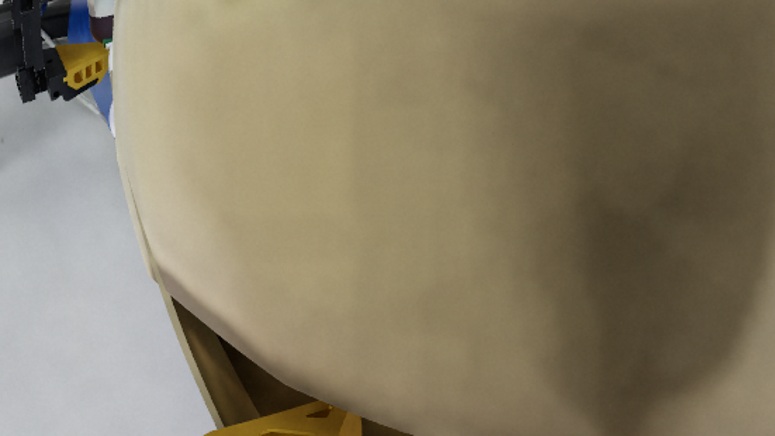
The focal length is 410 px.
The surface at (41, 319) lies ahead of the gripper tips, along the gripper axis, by 94 millimetres.
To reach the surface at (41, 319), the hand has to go left.
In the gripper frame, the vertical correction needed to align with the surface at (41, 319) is 70 millimetres down.
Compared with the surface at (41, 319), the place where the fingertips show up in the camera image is lower.
